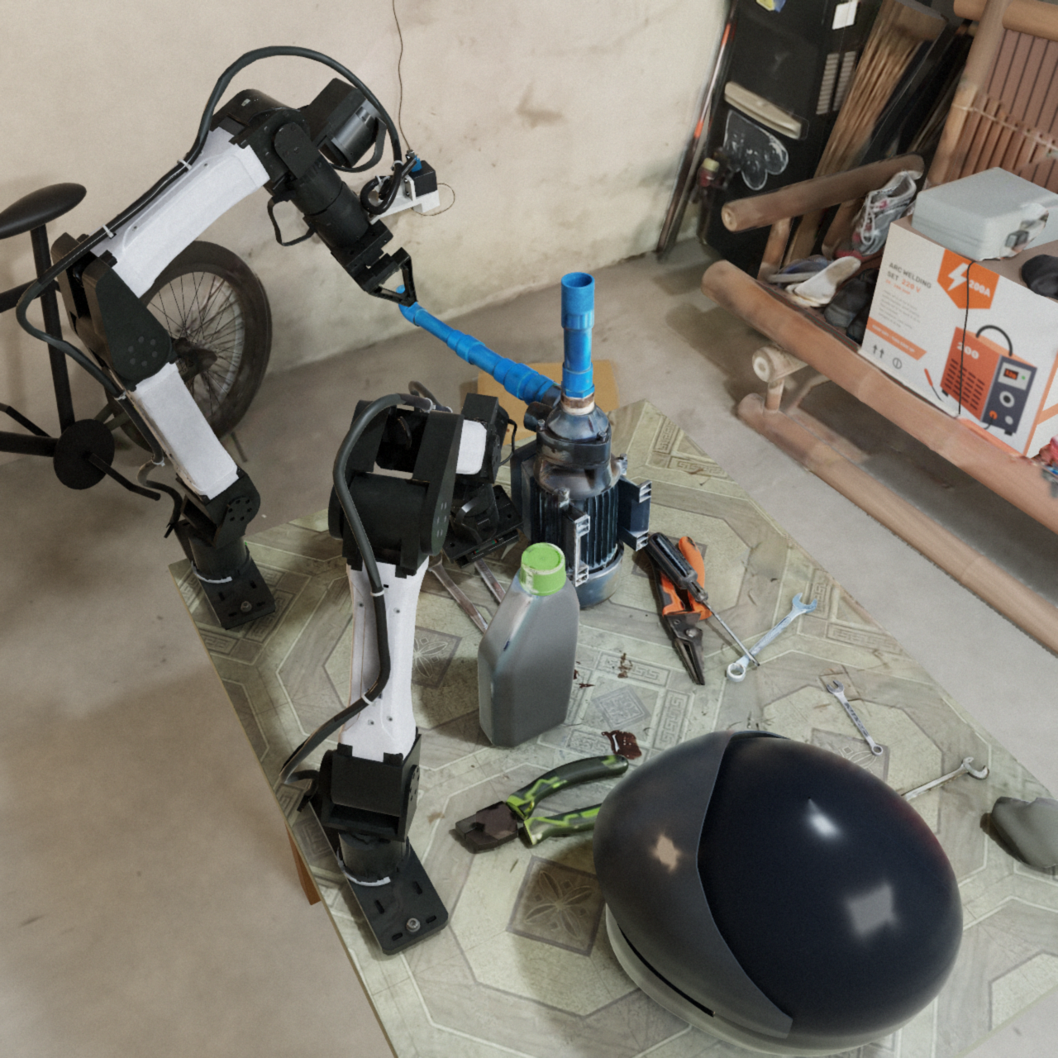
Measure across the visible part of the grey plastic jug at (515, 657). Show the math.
Real span ~ 10.6 cm
Edges: (477, 653), (574, 664)
Apparent span = sqrt((574 - 477)**2 + (664 - 653)**2) = 98 px
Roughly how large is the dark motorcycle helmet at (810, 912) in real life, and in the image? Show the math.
Real span ~ 30.0 cm
Edges: (600, 807), (947, 981)
Apparent span = sqrt((947 - 600)**2 + (981 - 807)**2) = 388 px
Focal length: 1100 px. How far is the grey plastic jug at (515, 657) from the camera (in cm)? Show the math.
Depth = focal length * real span / apparent span = 1100 * 10.6 / 98 = 119.0 cm
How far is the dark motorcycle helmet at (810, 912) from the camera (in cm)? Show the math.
Depth = focal length * real span / apparent span = 1100 * 30.0 / 388 = 85.1 cm
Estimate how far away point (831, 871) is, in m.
0.820
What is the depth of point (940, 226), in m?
2.161
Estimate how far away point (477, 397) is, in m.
1.250
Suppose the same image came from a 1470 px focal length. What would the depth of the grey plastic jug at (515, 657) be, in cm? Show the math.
Depth = focal length * real span / apparent span = 1470 * 10.6 / 98 = 159.0 cm
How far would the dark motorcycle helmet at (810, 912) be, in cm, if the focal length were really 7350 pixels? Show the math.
Depth = focal length * real span / apparent span = 7350 * 30.0 / 388 = 568.3 cm
